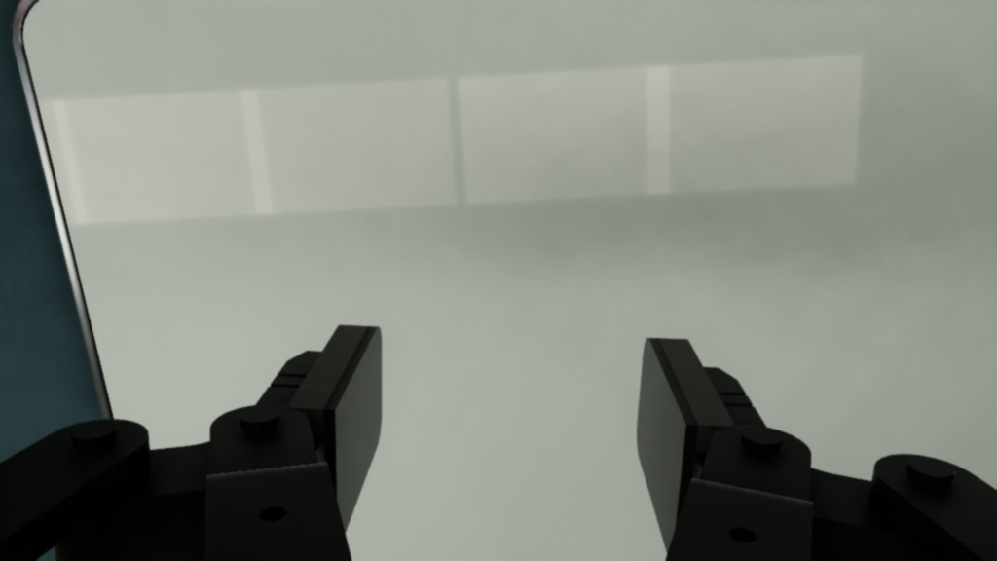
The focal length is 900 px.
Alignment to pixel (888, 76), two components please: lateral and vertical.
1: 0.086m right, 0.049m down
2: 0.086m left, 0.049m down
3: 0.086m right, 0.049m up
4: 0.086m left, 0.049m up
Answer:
3
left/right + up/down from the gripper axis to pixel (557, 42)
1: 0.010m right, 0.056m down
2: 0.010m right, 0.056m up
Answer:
2
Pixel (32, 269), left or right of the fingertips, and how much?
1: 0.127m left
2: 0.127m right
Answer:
1
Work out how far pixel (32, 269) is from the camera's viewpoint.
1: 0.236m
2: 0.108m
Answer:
1
